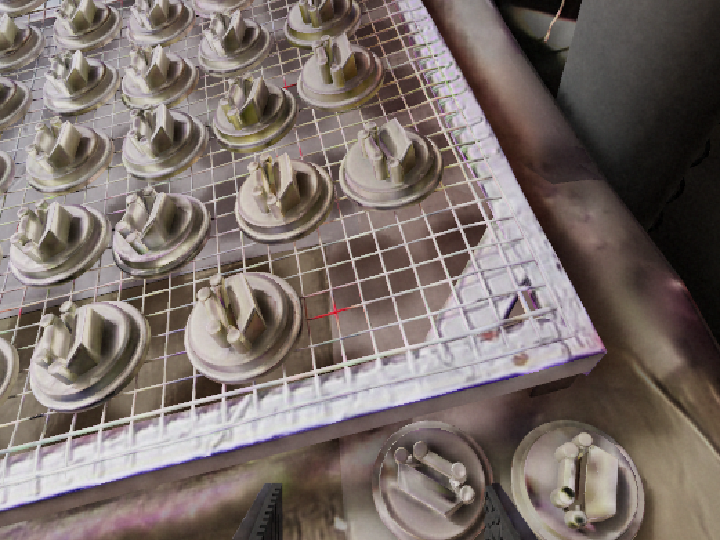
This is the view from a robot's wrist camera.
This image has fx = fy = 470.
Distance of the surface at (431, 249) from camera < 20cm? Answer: No.
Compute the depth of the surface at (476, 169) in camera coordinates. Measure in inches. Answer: Approx. 11.6in.
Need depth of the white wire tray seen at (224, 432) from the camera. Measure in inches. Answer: Approx. 9.1in.
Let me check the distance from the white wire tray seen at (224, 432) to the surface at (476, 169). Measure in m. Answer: Approx. 0.211m.
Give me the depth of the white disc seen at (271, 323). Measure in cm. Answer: Approx. 24.6cm.
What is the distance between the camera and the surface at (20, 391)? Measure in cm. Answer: Approx. 33.0cm.
